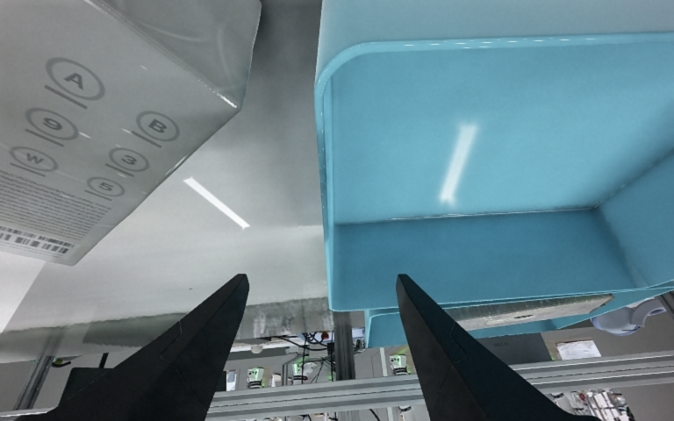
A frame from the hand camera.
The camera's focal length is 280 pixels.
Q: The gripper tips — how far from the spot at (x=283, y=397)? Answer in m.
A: 0.412 m
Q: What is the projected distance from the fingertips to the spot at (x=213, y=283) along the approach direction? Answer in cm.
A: 19.2 cm
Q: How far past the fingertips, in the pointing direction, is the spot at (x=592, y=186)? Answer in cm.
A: 15.2 cm
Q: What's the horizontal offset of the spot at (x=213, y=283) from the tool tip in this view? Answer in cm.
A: 18.4 cm to the left
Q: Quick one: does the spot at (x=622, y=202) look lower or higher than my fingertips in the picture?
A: higher
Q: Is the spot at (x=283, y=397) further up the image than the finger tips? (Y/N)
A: N
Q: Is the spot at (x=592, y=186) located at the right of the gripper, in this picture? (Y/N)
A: Y
